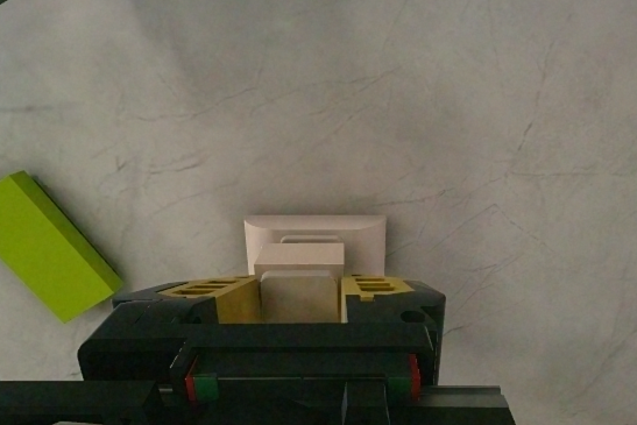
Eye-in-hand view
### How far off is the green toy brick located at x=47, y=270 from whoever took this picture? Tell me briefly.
The camera is separated from the green toy brick located at x=47, y=270 by 19.9 centimeters.

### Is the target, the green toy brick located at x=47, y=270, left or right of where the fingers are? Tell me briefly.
The green toy brick located at x=47, y=270 lies to the gripper's left.

